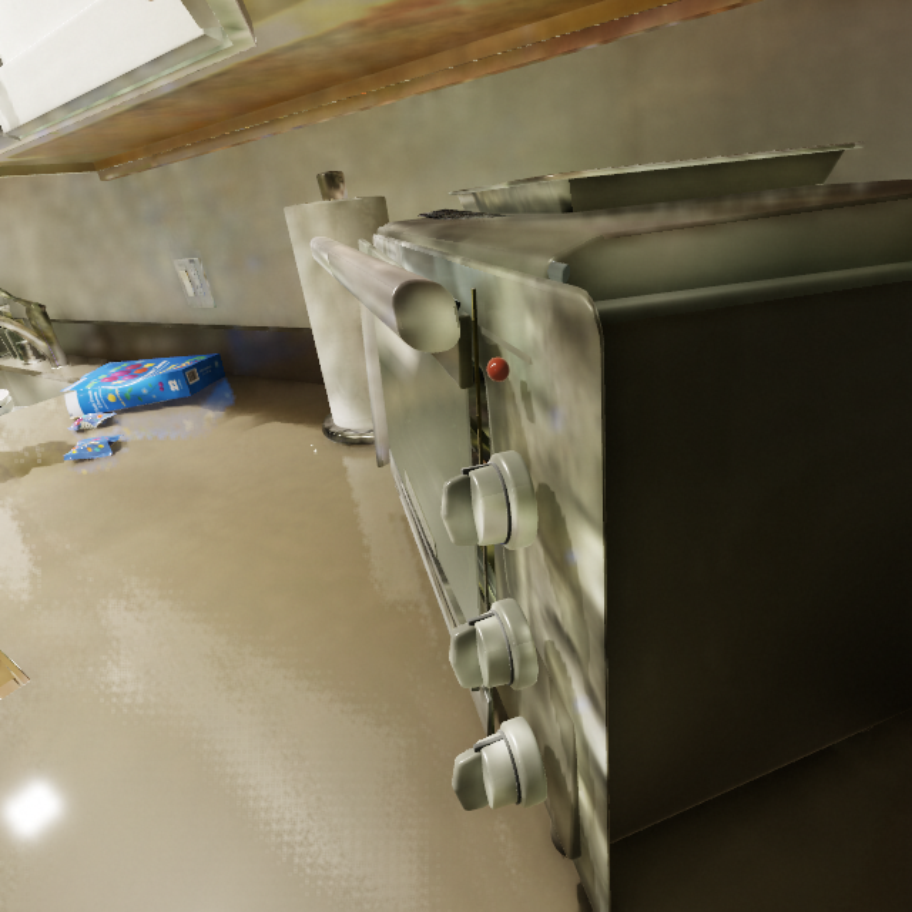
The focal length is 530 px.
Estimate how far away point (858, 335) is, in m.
0.175
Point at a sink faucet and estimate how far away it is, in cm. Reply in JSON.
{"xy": [36, 319], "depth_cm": 143.4}
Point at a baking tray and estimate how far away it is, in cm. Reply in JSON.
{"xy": [596, 187], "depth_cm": 27.2}
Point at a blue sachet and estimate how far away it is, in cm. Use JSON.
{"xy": [94, 449], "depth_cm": 83.2}
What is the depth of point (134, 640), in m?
0.449
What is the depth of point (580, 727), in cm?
20.0
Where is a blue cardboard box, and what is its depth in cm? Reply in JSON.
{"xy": [146, 389], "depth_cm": 100.6}
